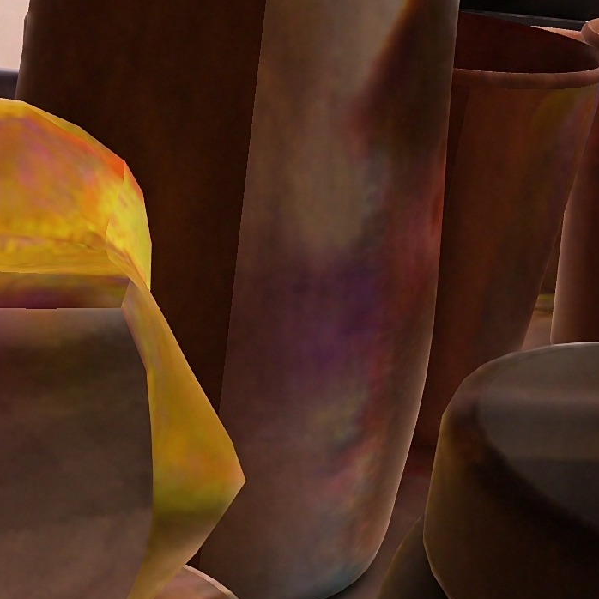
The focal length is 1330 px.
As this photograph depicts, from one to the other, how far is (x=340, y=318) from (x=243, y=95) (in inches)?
2.21

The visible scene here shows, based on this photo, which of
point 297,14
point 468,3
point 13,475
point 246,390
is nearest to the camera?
point 13,475

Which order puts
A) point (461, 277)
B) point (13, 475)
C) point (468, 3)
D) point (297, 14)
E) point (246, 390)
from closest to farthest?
point (13, 475) → point (297, 14) → point (246, 390) → point (461, 277) → point (468, 3)

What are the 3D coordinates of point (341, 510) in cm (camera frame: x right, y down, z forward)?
(1.0, 5.1, 32.5)

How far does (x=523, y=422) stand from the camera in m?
0.138

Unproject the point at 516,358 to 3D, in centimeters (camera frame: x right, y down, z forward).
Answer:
(2.5, 0.7, 15.4)

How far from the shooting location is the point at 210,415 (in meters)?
0.207

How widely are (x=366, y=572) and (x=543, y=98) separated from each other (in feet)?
0.472

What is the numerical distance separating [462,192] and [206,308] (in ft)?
0.405

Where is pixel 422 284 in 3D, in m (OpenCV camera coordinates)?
(0.030, -0.004, 0.323)

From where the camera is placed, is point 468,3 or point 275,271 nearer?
point 275,271

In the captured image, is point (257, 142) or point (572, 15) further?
point (572, 15)

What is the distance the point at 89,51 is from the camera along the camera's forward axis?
28.8 cm

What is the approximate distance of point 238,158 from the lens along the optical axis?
284 mm

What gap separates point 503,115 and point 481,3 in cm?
35.5

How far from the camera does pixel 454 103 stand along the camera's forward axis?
0.376m

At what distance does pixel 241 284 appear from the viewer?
0.956 feet

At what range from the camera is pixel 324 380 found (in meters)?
0.305

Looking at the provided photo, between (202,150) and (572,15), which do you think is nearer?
(202,150)

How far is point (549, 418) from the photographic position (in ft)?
0.458

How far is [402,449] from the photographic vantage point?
34.1cm

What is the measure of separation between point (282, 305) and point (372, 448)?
0.050 metres

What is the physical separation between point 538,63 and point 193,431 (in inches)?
12.02
